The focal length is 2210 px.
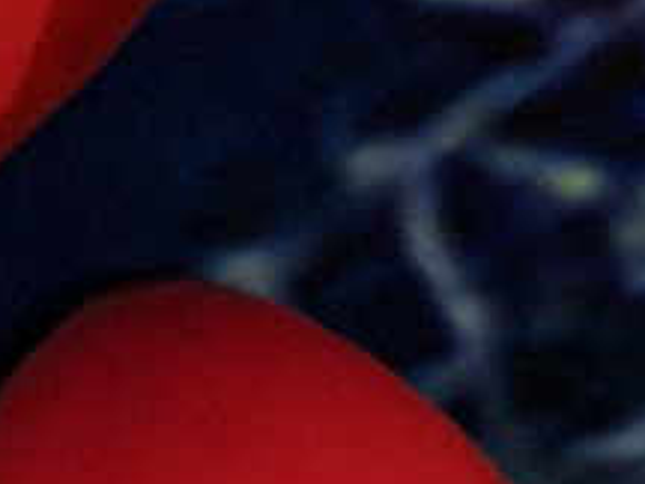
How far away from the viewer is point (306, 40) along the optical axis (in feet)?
0.580

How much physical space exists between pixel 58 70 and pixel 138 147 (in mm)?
55

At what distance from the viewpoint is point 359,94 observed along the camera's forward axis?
179mm

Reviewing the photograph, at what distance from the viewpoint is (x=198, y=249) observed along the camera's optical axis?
0.187 meters

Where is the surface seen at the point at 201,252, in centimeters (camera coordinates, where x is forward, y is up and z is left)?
(18.7, -0.1, 1.0)

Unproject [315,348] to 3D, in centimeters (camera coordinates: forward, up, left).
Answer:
(13.7, -0.7, 0.0)

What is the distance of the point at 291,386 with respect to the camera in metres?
0.135

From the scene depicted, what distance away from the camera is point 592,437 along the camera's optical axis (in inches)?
7.71

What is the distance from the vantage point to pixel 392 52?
0.177m

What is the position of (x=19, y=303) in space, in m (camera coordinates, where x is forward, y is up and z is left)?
(0.191, -0.005, 0.026)

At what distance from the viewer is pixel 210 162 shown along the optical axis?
183mm

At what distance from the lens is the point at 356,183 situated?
0.602ft

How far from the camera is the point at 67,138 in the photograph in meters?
0.182
